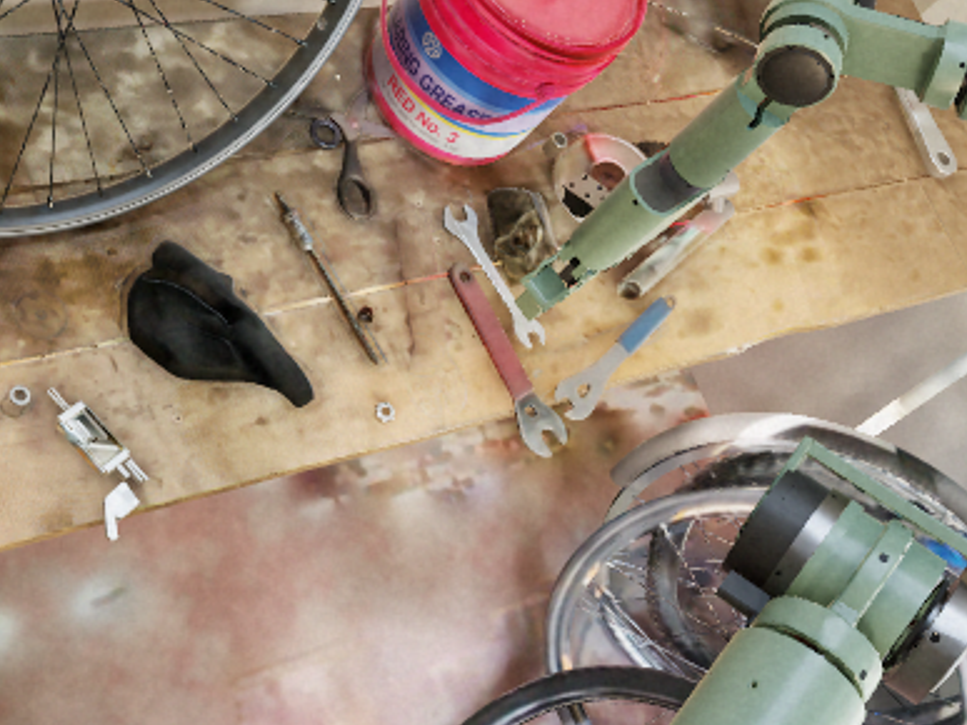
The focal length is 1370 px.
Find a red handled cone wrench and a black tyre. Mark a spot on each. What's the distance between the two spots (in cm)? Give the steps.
Red handled cone wrench: pixel (503, 348), depth ≈ 125.6 cm
Black tyre: pixel (530, 703), depth ≈ 190.9 cm
Difference across the image ≈ 43.1 cm
Depth difference = 190.9 − 125.6 = 65.3 cm
Distance = √(difference across the image² + depth difference²) = √(43.1² + 65.3²) = 78.2 cm
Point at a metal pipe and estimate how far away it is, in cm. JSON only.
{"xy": [635, 283], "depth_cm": 135.8}
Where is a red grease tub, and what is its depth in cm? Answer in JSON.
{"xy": [436, 51], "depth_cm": 119.1}
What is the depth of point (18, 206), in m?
1.083
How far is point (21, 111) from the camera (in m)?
1.131
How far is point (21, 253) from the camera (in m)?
1.090
